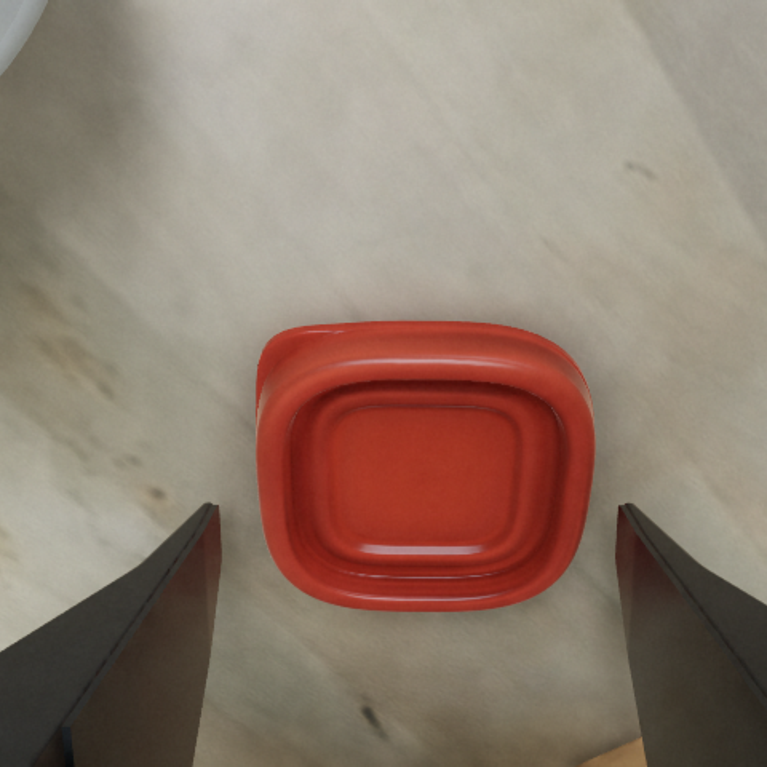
Please estimate how far the red lid at [397, 451] lies ahead of the gripper tips along its pointing axis. Reply in plain English.
The red lid at [397, 451] is 1.3 centimetres ahead.
In the wrist-mounted camera's picture, how far above or below the tool's aim does the point at [226, 684] appear? Reply in plain English.
You need 5.9 centimetres down.
Operator question: how far should I jog the arm left/right and up/down to center on the red lid at [397, 451]? Reply in plain English.
It needs 0.4 centimetres left and 1.2 centimetres up.
Tell the distance of the fingers tips to the point at [700, 476]. Reply in plain English.
My estimate: 6.3 centimetres.
